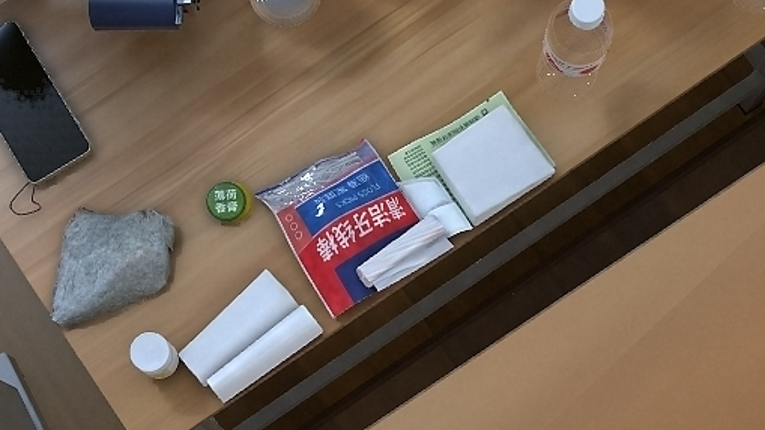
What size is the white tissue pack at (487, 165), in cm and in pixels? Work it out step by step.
Real span ≈ 9.4 cm
Opposite edges: (450, 190), (528, 138)
Apparent span = √((528 - 450)² + (190 - 138)²) = 94 px
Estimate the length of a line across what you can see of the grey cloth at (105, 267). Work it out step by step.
Real span ≈ 10.9 cm
Opposite edges: (60, 262), (168, 275)
Apparent span = √((168 - 60)² + (275 - 262)²) = 109 px
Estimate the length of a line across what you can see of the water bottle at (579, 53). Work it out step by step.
Real span ≈ 6.0 cm
Opposite edges: (542, 40), (602, 62)
Apparent span = √((602 - 542)² + (62 - 40)²) = 64 px
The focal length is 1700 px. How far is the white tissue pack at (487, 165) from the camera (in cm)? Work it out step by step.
Depth = focal length · real span / apparent span = 1700 · 9.4 / 94 = 170.0 cm
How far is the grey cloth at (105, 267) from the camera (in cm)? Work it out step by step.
Depth = focal length · real span / apparent span = 1700 · 10.9 / 109 = 170.0 cm
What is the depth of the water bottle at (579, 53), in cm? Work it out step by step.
Depth = focal length · real span / apparent span = 1700 · 6.0 / 64 = 159.4 cm
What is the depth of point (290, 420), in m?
2.44
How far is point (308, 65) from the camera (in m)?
1.75
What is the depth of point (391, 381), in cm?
244.5
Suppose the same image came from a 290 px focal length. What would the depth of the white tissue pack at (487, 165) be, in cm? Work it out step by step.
Depth = focal length · real span / apparent span = 290 · 9.4 / 94 = 29.0 cm
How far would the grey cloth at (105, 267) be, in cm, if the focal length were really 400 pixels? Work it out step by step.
Depth = focal length · real span / apparent span = 400 · 10.9 / 109 = 40.0 cm
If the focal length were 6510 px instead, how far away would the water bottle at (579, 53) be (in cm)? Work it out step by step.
Depth = focal length · real span / apparent span = 6510 · 6.0 / 64 = 610.3 cm
